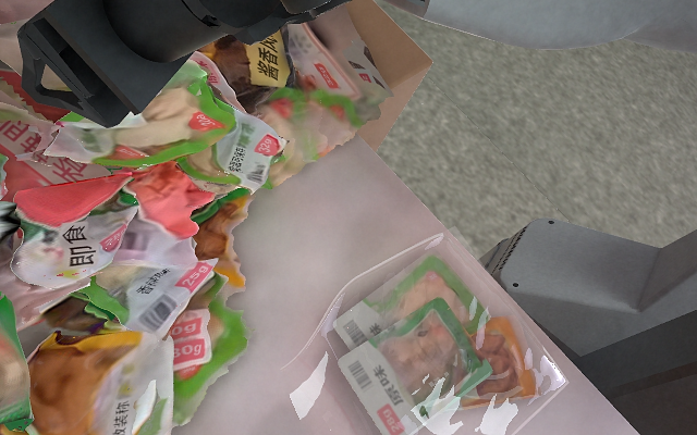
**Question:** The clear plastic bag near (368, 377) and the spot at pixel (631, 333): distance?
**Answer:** 0.732 metres

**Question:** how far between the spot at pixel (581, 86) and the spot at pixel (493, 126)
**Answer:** 0.449 metres

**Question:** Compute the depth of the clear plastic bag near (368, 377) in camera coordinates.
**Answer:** 0.470 metres

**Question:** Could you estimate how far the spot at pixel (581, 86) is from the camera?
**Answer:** 2.013 metres

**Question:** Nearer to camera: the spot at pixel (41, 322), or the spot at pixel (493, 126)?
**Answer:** the spot at pixel (41, 322)

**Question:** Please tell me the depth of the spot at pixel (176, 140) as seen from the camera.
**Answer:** 0.442 metres

